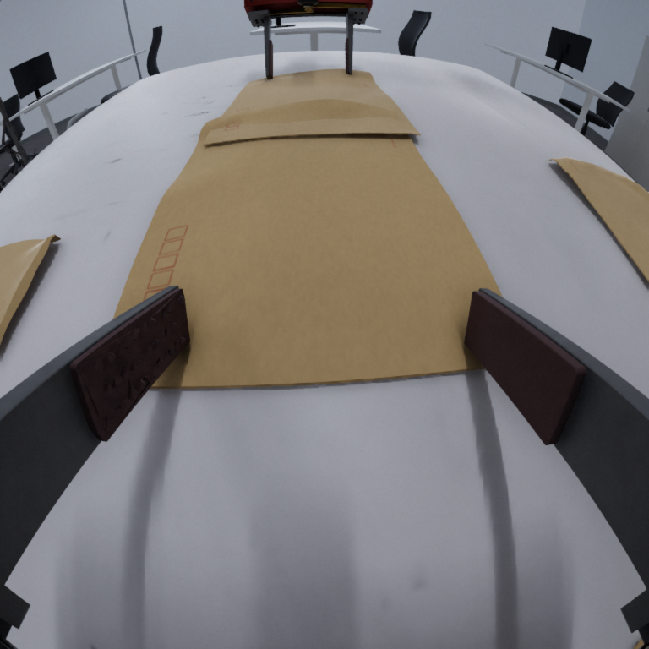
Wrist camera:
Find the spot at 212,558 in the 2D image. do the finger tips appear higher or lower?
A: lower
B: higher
B
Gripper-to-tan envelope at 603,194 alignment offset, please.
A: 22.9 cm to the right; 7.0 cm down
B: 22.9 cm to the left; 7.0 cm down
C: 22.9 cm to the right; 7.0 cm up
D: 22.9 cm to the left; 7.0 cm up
C
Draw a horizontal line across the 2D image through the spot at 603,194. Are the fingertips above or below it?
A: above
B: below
B
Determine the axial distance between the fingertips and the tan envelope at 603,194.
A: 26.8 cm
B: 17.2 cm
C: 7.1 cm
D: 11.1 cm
D
